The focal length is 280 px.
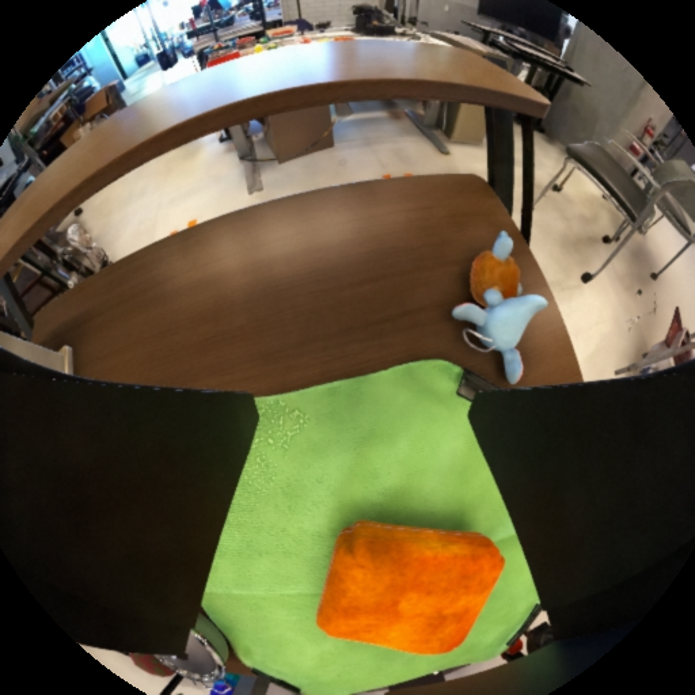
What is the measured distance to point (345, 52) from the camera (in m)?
0.124

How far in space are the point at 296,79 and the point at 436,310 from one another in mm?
186

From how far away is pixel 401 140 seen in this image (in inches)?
49.46

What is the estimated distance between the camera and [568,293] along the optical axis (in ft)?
3.228

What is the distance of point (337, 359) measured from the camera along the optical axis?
0.629ft

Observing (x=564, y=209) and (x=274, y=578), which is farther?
(x=564, y=209)

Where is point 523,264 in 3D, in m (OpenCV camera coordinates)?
(0.163, -0.078, 0.213)

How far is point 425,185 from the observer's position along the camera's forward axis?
23.8cm

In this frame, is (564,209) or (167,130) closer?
(167,130)

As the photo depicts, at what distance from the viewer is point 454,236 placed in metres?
0.220

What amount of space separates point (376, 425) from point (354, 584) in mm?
101

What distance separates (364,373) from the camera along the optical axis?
18.9 cm

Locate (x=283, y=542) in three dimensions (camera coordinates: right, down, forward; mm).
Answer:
(-45, 135, 154)

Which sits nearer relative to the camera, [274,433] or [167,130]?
[167,130]

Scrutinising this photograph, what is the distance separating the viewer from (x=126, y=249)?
1080mm

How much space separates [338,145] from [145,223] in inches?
45.00

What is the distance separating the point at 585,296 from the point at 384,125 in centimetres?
149.4
